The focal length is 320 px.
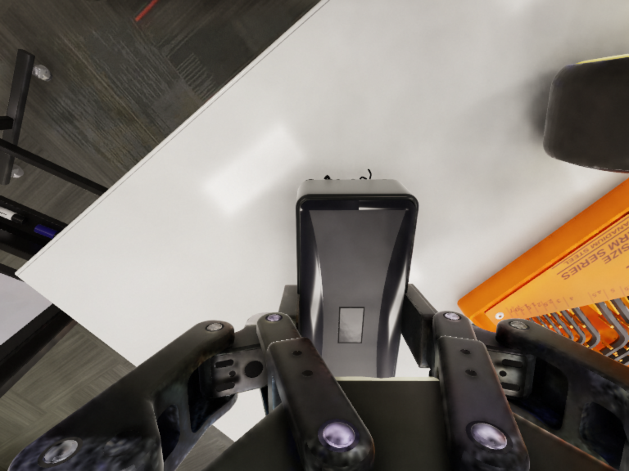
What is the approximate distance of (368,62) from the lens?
14.8cm

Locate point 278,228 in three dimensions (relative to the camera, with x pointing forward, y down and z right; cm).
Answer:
(18.2, -0.4, -2.0)

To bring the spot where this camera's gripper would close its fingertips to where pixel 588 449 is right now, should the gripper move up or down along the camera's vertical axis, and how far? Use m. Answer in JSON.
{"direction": "down", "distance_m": 0.021}

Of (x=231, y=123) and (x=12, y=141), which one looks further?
(x=12, y=141)

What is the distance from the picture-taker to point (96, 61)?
107.9cm

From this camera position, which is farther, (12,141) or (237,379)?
(12,141)

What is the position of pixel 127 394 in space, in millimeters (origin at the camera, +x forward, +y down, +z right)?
(70, 35, -41)

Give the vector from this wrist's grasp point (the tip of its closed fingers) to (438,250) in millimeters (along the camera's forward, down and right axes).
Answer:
(33, -23, 58)

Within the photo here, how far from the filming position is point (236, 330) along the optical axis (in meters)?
0.212

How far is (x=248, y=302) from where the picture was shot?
0.203m

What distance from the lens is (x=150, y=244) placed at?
0.608 ft

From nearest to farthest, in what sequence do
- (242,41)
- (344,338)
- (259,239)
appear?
(344,338) < (259,239) < (242,41)

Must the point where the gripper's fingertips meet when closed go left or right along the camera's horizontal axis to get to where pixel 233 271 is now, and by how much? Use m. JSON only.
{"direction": "left", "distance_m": 0.065}

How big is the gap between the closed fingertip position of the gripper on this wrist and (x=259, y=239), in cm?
6.4

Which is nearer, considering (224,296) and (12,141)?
(224,296)

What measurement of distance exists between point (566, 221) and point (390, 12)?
149 mm

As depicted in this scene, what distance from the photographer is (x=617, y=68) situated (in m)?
0.108

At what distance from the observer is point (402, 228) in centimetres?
12.5

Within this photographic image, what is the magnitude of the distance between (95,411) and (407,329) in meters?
0.110

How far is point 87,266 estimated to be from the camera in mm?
191

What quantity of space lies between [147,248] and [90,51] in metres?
1.264

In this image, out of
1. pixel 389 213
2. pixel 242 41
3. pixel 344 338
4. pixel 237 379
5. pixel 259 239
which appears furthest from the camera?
pixel 242 41

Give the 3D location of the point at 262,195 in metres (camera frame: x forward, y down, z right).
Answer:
(0.174, -0.022, -0.029)

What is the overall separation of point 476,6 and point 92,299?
262mm

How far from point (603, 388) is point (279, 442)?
0.077 meters

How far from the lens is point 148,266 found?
0.628 ft

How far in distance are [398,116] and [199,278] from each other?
0.146 meters
